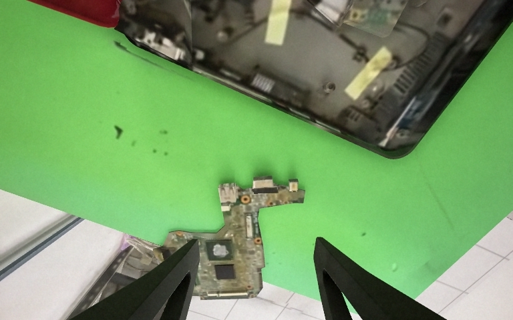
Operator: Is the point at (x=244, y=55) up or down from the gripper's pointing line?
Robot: up
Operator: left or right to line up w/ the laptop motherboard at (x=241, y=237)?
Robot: left
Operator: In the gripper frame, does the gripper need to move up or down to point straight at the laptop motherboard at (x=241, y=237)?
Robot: down
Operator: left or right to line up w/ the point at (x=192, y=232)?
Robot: left
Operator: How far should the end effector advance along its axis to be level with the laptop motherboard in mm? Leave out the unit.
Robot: 58
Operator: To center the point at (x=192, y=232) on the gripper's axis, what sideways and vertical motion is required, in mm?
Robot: left: 56, down: 41
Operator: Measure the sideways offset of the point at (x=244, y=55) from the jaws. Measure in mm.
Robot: left: 8
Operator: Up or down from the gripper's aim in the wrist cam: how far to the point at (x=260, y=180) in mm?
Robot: up: 13
